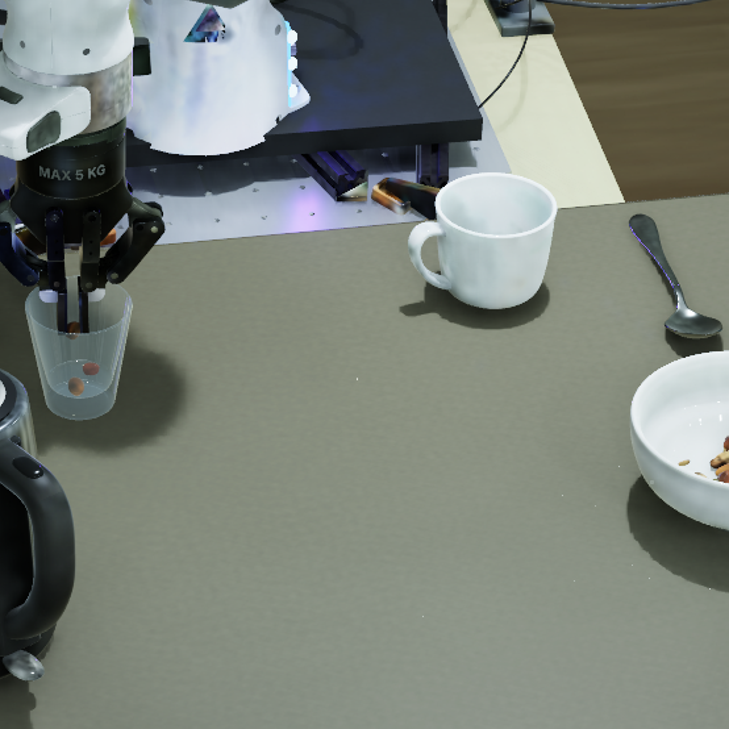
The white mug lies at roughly 9 ft from the camera.
